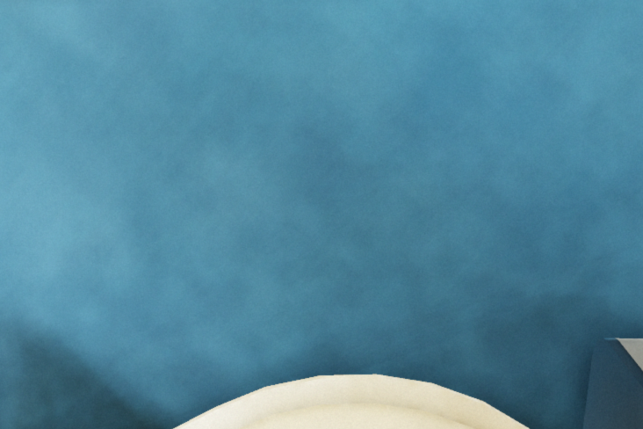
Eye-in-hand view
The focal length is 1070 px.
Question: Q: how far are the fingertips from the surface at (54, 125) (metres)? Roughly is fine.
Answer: 0.05 m

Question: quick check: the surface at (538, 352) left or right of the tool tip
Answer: right

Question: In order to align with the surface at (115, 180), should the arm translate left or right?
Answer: left

